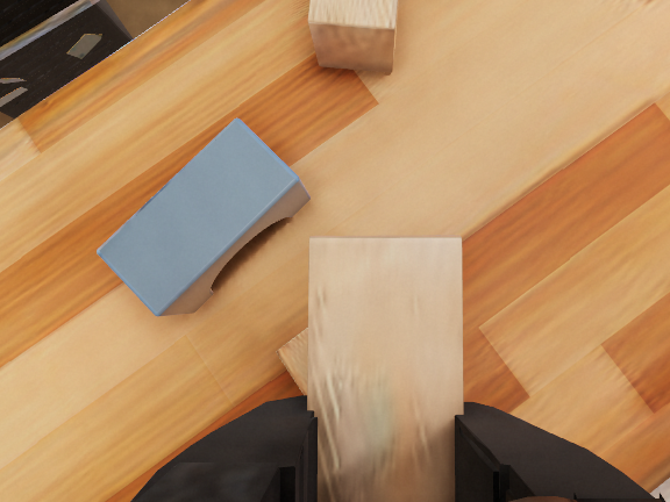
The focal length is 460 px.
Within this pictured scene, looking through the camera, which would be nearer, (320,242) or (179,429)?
(320,242)

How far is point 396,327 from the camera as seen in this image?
84 millimetres

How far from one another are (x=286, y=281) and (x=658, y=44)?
6.63 inches

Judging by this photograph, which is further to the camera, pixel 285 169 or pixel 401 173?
pixel 401 173

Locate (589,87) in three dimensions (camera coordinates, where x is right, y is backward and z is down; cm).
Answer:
(9.7, -16.9, -6.2)

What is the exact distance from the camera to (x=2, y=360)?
17.8 centimetres

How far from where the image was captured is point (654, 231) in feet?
0.527

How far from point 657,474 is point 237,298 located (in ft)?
0.529

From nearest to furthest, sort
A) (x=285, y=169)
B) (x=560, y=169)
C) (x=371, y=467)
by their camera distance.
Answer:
(x=371, y=467), (x=285, y=169), (x=560, y=169)

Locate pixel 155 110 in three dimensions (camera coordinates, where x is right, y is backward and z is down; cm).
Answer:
(-6.9, -18.3, -5.4)

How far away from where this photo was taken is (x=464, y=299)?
165 mm

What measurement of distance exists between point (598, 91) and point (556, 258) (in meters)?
0.067

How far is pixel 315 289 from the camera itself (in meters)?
0.086

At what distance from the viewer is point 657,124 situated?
6.48 inches

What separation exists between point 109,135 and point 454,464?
0.559ft

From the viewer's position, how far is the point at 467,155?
17.0 cm

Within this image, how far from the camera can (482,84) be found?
173 millimetres
